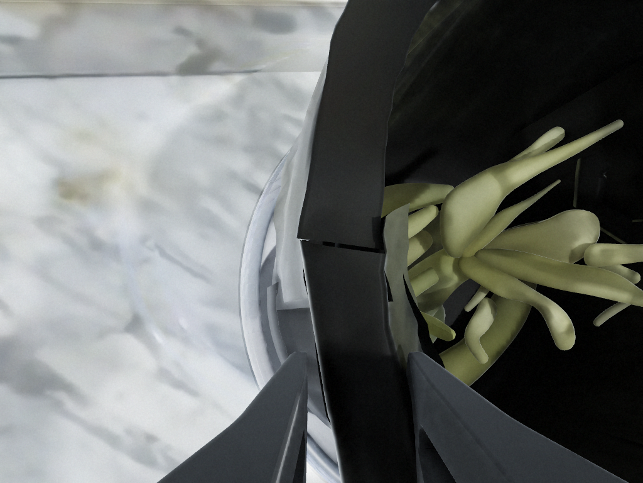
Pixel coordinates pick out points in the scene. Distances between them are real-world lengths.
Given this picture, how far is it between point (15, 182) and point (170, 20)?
0.214m

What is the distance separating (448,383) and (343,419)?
25mm

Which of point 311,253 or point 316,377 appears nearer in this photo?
point 311,253

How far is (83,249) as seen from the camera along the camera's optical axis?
46.8 centimetres

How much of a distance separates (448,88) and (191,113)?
327mm

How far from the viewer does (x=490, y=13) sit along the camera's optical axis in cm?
20.3

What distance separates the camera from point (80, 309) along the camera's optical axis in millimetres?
457

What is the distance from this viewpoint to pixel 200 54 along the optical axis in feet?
1.624

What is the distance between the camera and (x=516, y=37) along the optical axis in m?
0.229

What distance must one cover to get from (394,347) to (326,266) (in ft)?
0.068

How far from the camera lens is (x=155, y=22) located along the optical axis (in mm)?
437

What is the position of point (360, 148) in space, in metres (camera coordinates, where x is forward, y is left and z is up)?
(0.104, -0.008, 0.020)

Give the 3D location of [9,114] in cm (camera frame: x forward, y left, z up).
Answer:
(47.8, 30.7, 12.4)

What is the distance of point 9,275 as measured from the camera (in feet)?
1.477

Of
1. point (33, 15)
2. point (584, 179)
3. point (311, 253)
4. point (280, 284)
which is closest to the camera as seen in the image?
point (311, 253)

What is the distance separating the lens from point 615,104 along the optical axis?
0.254 m

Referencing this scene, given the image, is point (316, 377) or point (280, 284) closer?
point (316, 377)

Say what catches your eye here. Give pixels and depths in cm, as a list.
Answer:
- green plant (556,239): 24.9 cm
